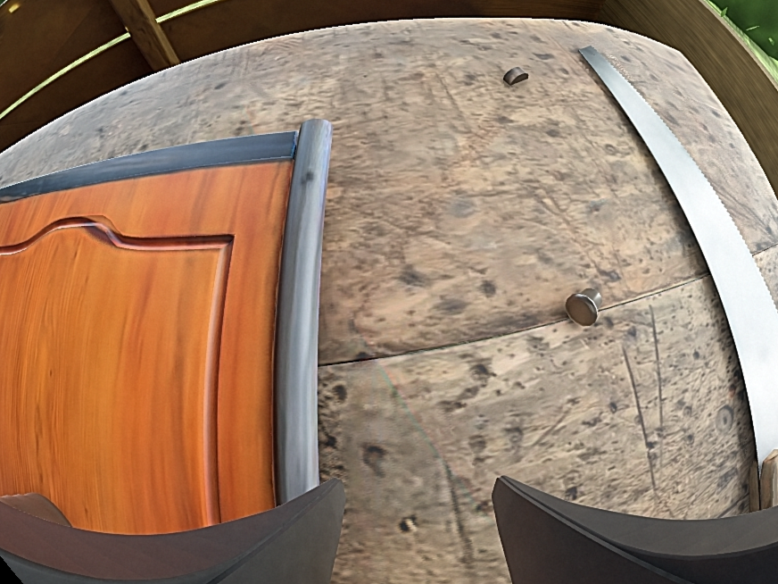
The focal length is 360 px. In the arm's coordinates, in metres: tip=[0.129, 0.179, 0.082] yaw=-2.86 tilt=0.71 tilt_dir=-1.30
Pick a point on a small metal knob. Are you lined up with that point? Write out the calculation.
Small metal knob: pixel (577, 303)
Where the gripper would land, going straight down: (413, 448)
Offset right in the picture ≈ 0.092 m
Offset up in the picture ≈ 0.074 m
Picture right, in the arm's axes = (cos(yaw), sin(yaw)) = (cos(-2.86), sin(-2.86)) = (-0.961, -0.278)
Picture up, in the arm's axes = (-sin(yaw), cos(yaw)) = (0.278, -0.961)
Move = offset right * picture right + offset up * picture up = 0.092 * (-0.961, -0.278) + 0.074 * (0.278, -0.961) = (-0.068, -0.097) m
New position = tip + move = (0.129, 0.179) + (-0.068, -0.097) = (0.061, 0.082) m
Length of the move = sqrt((-0.068)^2 + (-0.097)^2) = 0.118 m
Lined up (within 0.02 m)? 0.118 >= 0.02, so no
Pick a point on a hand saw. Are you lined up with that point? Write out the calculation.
Hand saw: pixel (692, 191)
Where the gripper would land, going straight down: (413, 448)
Offset right in the picture ≈ 0.231 m
Offset up in the picture ≈ 0.161 m
Picture right, in the arm's axes = (cos(yaw), sin(yaw)) = (cos(-2.86), sin(-2.86)) = (-0.961, -0.278)
Picture up, in the arm's axes = (-sin(yaw), cos(yaw)) = (0.278, -0.961)
Move = offset right * picture right + offset up * picture up = 0.231 * (-0.961, -0.278) + 0.161 * (0.278, -0.961) = (-0.177, -0.219) m
New position = tip + move = (0.129, 0.179) + (-0.177, -0.219) = (-0.048, -0.040) m
Length of the move = sqrt((-0.177)^2 + (-0.219)^2) = 0.282 m
Lined up (within 0.02 m)? 0.282 >= 0.02, so no
